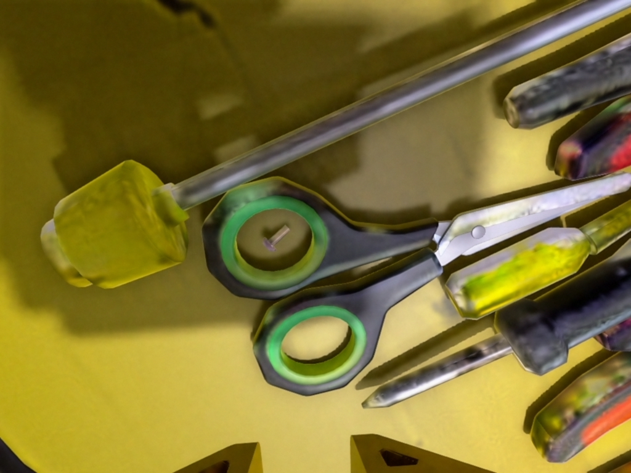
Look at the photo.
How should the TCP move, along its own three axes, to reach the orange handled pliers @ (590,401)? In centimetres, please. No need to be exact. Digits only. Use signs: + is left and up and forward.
[-10, -3, 5]
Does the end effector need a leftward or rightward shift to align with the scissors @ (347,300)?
right
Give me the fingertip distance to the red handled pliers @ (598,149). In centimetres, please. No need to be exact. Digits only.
11
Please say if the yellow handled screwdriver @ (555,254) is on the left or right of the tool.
right
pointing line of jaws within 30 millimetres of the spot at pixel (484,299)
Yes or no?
no
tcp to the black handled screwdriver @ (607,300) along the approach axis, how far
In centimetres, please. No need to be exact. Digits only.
4
